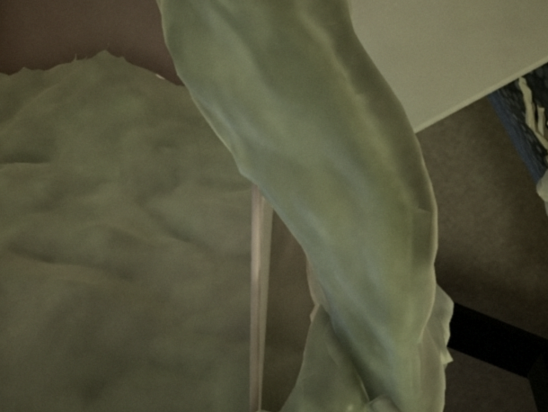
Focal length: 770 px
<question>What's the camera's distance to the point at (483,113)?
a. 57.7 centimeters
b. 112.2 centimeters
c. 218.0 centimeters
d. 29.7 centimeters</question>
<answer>b. 112.2 centimeters</answer>
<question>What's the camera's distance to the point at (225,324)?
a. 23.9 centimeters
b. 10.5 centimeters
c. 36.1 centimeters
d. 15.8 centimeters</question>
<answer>a. 23.9 centimeters</answer>
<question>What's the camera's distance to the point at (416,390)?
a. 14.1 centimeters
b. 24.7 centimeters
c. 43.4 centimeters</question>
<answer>a. 14.1 centimeters</answer>
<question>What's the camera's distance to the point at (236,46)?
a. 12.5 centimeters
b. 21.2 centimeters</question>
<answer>a. 12.5 centimeters</answer>
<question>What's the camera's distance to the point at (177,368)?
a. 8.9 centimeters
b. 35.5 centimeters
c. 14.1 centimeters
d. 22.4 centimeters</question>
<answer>d. 22.4 centimeters</answer>
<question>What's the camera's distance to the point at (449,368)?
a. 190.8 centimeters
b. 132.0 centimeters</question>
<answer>b. 132.0 centimeters</answer>
